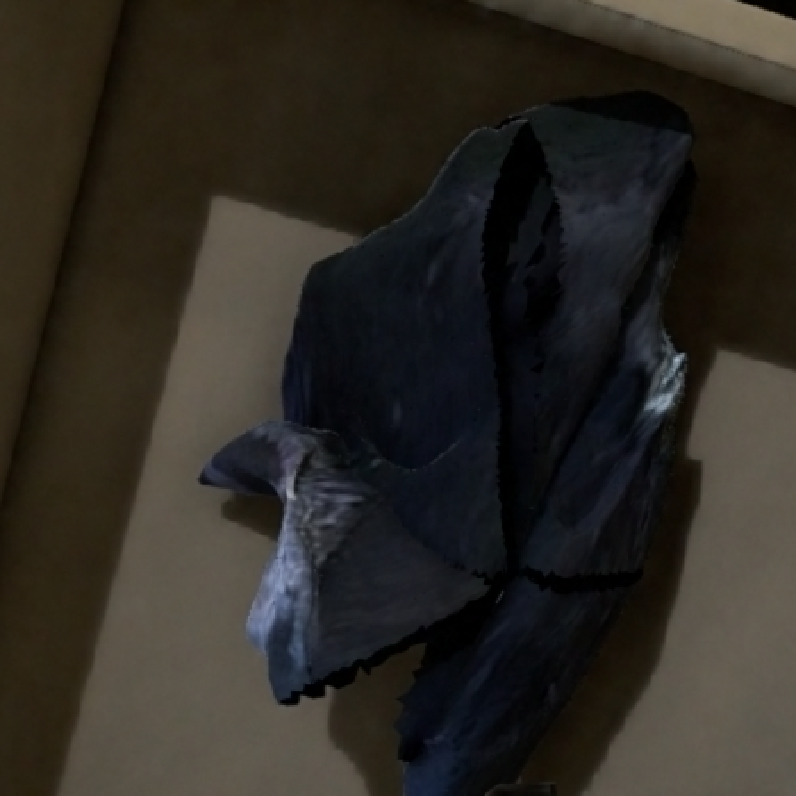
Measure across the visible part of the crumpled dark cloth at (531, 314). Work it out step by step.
Real size ≈ 13.6 cm
Opposite edges: (336, 688), (648, 91)
Size in the image = √((648 - 336)² + (688 - 91)²) = 674 px
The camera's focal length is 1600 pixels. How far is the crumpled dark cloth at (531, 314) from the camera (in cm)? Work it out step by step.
Distance = focal length × real size / size in the image = 1600 × 13.6 / 674 = 32.3 cm
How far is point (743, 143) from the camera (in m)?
0.375
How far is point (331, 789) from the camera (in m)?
0.401
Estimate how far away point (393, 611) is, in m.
0.325
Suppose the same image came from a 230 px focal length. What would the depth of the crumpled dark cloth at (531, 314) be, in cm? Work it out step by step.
Distance = focal length × real size / size in the image = 230 × 13.6 / 674 = 4.6 cm
